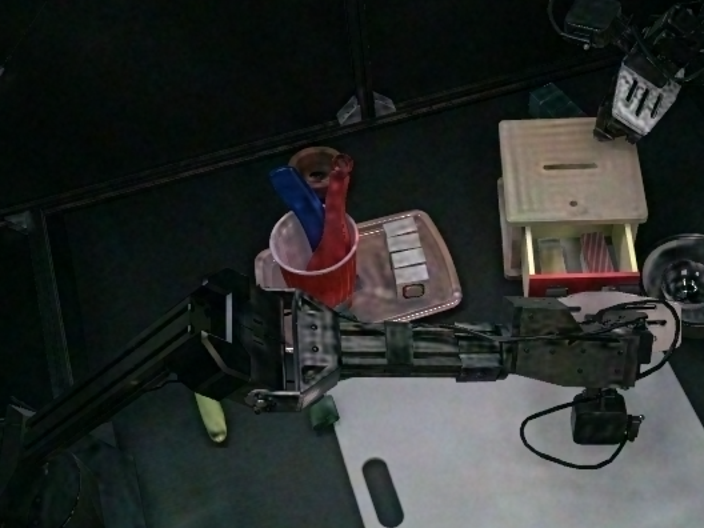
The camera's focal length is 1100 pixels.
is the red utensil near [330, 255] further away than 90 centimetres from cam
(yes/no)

yes

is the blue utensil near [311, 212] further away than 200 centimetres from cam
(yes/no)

no

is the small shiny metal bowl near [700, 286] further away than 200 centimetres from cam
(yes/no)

no

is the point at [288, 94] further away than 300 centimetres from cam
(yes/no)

no

